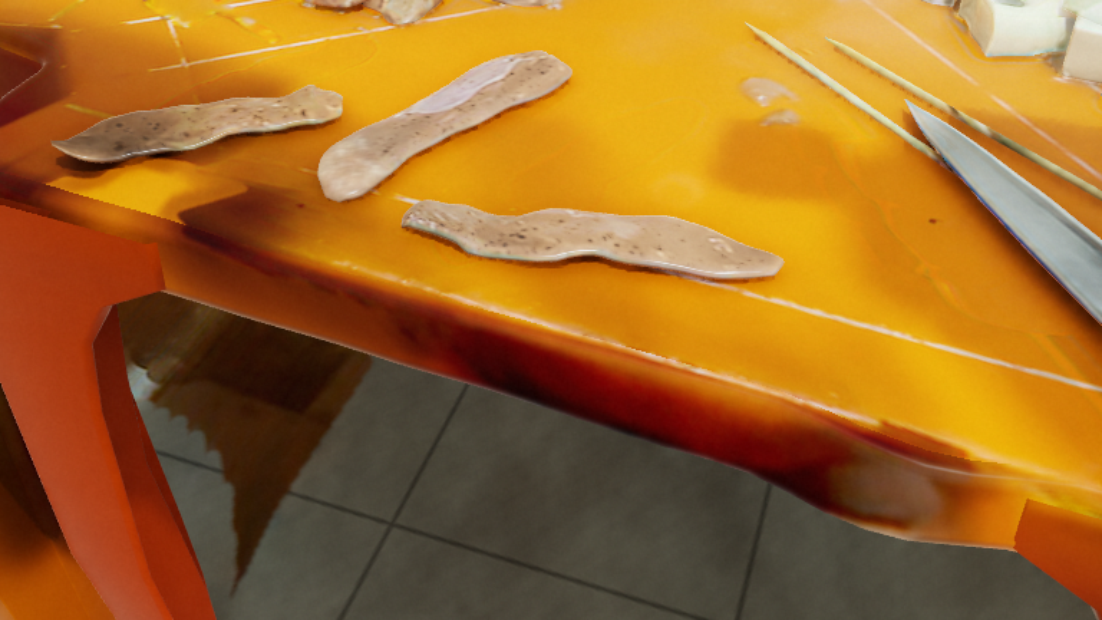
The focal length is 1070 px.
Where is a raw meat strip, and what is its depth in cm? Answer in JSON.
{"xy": [500, 236], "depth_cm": 38.5}
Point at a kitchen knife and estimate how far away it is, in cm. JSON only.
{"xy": [1061, 234], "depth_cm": 39.0}
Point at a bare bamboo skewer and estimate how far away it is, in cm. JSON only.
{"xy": [857, 55], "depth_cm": 48.5}
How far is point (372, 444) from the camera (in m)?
1.247
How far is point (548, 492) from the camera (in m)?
1.201
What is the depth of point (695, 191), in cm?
41.6
